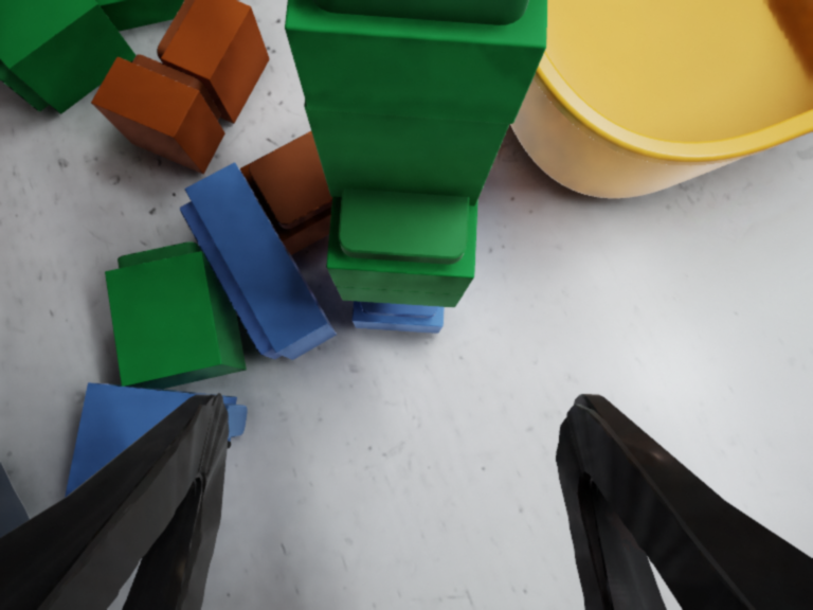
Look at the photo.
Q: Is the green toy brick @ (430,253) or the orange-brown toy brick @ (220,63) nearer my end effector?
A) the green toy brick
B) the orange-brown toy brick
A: A)
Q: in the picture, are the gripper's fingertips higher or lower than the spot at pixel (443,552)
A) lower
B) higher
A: B)
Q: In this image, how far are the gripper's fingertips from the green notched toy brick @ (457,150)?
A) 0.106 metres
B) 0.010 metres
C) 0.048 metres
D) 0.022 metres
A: C)
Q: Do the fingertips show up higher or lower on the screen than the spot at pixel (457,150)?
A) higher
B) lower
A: B)
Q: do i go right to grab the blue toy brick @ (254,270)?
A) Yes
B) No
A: B)
